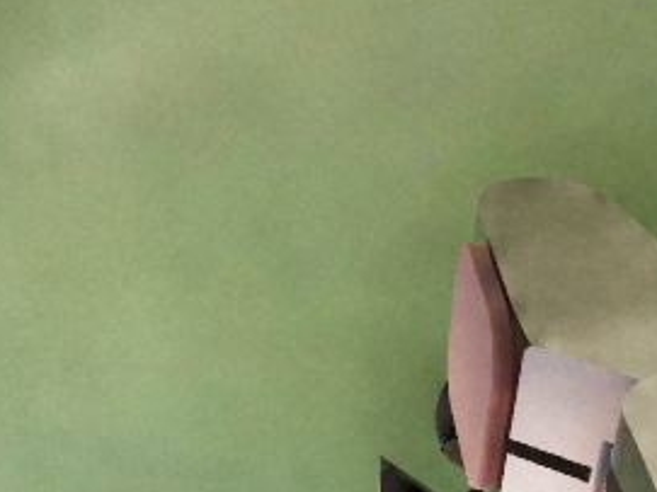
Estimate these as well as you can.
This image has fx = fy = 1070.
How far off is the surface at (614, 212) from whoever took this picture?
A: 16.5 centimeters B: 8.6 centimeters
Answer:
A
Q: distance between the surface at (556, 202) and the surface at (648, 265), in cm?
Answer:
2.0 centimeters.
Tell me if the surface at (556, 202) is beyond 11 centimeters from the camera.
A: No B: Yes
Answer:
B
